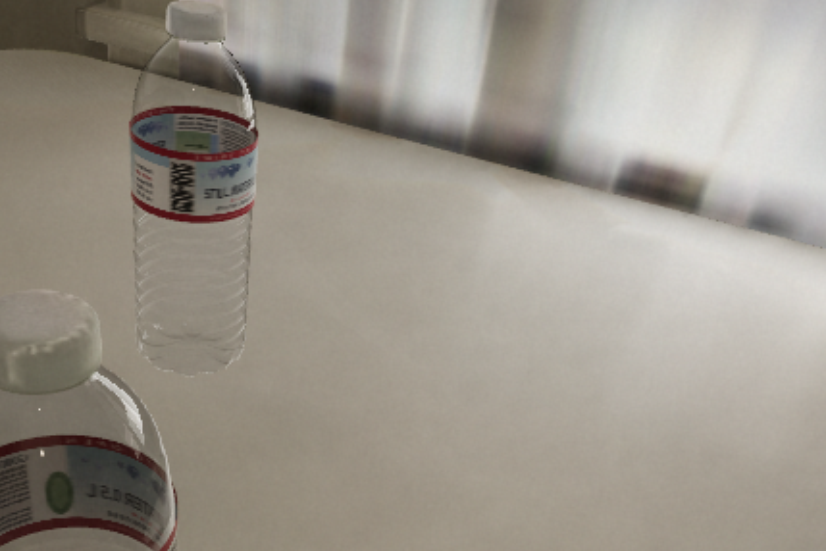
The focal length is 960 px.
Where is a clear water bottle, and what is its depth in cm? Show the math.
Position in the image: (206, 278)
Opposite edges: (193, 40), (193, 375)
Apparent size = 375 − 40 = 335 px
Physical size ≈ 17.7 cm
Depth = focal length × physical size / apparent size = 960 × 17.7 / 335 = 50.7 cm
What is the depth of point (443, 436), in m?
0.533
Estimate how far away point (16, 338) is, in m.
0.214
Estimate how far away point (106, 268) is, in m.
0.629
